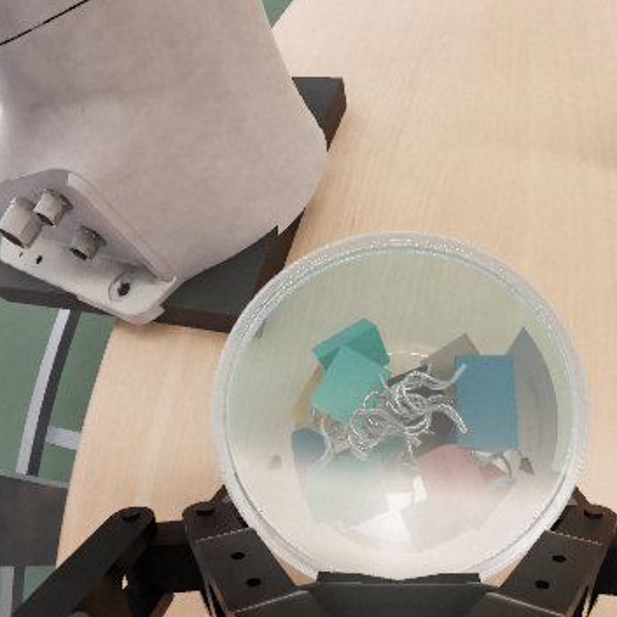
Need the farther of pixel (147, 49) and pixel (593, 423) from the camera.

pixel (593, 423)

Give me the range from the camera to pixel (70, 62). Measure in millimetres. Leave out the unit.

132

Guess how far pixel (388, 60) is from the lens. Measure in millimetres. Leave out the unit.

319

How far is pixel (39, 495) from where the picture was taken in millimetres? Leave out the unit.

369

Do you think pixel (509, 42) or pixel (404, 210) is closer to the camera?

pixel (404, 210)

